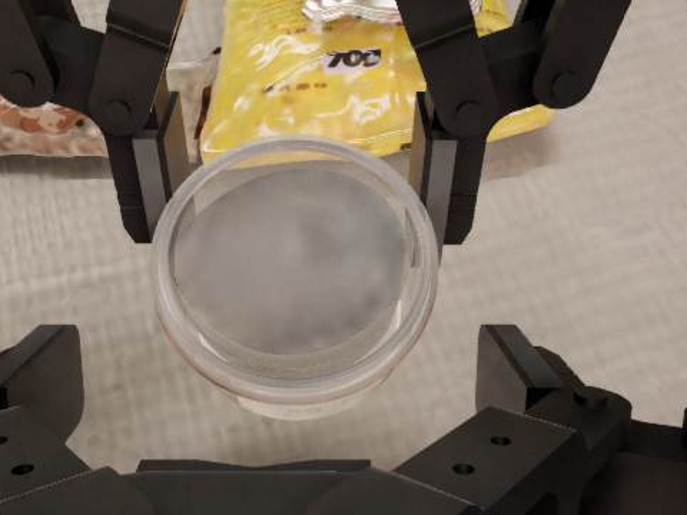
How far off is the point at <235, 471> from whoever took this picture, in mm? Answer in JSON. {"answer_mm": 96}
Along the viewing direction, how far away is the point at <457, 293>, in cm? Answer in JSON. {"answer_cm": 37.9}
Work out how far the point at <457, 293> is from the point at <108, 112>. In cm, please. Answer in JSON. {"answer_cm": 25.7}
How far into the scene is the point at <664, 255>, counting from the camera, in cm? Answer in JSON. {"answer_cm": 39.0}
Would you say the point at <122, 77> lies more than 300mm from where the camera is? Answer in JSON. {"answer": false}
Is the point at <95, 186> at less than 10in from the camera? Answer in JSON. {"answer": false}
